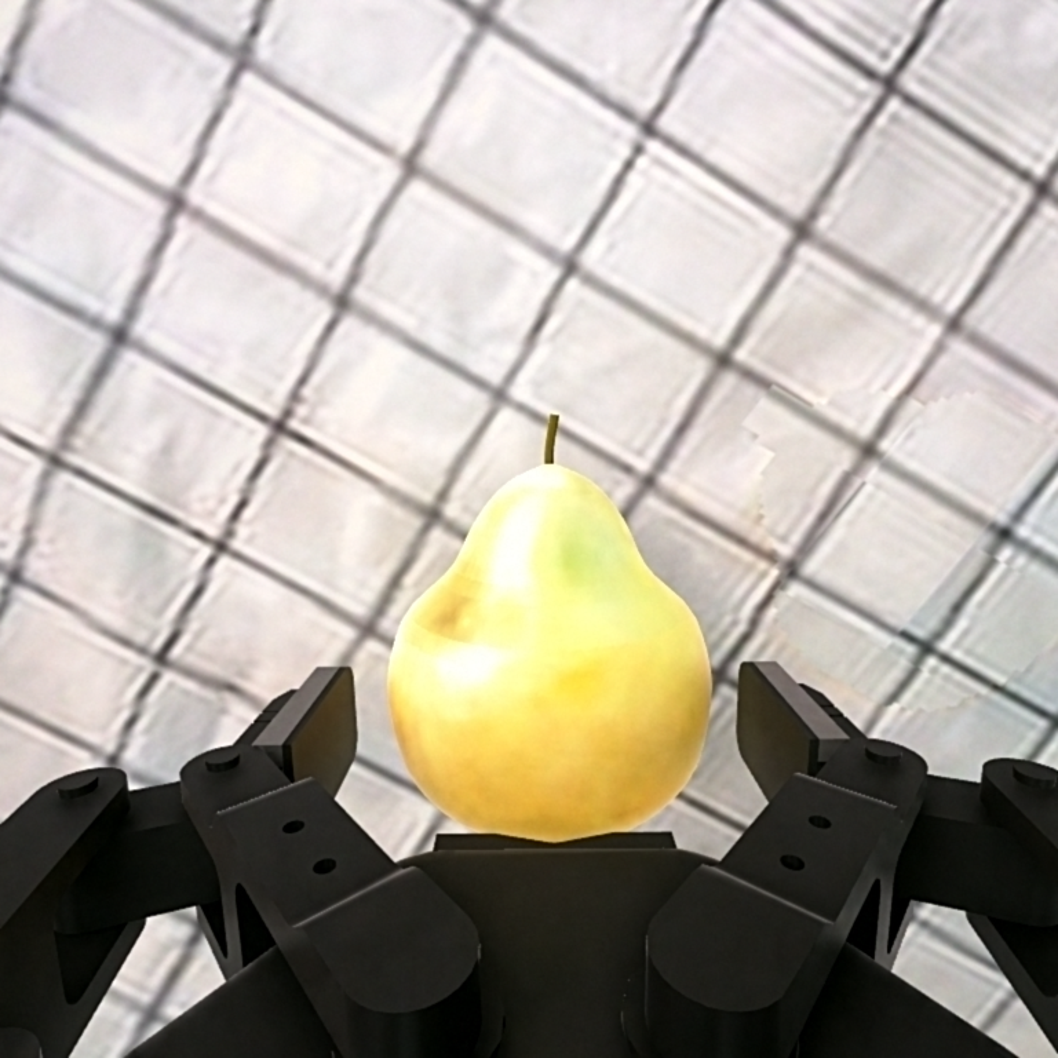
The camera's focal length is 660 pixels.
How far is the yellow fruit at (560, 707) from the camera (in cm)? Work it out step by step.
Actual span ≈ 6.5 cm
Edge pixels: (458, 556), (639, 825)
Apparent span = sqrt((639 - 458)^2 + (825 - 556)^2) = 324 px
Depth = focal length * actual span / apparent span = 660 * 6.5 / 324 = 13.2 cm
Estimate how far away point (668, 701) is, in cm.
12.6
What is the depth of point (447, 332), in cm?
17.7
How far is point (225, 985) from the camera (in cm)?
6.4
